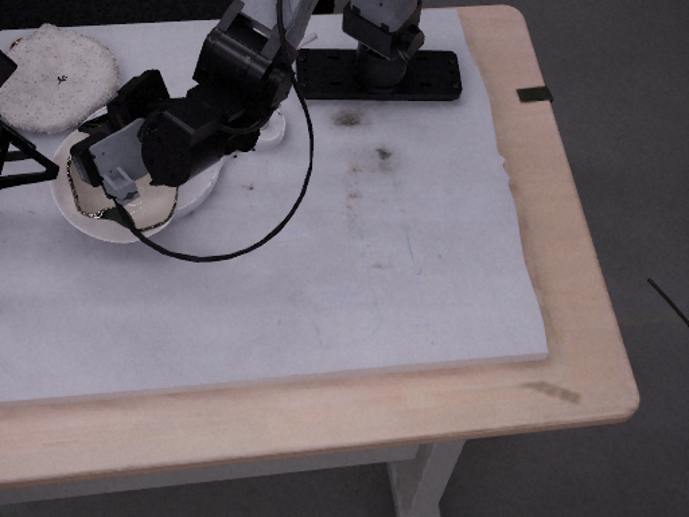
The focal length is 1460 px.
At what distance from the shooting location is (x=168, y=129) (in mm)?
1335

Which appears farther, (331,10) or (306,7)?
(331,10)

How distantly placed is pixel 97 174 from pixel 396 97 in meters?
0.471

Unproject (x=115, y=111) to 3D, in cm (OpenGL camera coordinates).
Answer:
(-22.5, 14.5, -143.5)

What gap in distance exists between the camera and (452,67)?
70.30 inches

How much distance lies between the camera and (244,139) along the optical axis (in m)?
1.410

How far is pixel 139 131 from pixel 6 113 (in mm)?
361

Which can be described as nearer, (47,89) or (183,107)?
(183,107)

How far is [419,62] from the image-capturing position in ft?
5.854

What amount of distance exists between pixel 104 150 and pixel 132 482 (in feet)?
2.043

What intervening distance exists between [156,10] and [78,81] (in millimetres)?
394

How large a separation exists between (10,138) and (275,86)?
274 millimetres

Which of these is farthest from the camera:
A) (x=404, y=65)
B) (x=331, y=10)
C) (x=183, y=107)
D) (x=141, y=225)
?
(x=331, y=10)

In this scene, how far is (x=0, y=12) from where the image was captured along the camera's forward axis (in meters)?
2.030

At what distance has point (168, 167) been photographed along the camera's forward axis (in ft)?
4.442

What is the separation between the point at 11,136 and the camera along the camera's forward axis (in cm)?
142.9

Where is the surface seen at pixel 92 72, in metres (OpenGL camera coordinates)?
(-0.294, 0.217, -1.705)

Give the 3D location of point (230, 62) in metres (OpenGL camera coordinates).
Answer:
(-0.106, 0.182, -1.359)

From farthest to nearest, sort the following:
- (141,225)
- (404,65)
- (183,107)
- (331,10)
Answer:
(331,10) > (404,65) > (141,225) > (183,107)

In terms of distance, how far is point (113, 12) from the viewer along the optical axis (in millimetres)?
2052

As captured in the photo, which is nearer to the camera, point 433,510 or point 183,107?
point 183,107

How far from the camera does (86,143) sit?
1408 mm

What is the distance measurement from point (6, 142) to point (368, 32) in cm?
44.1
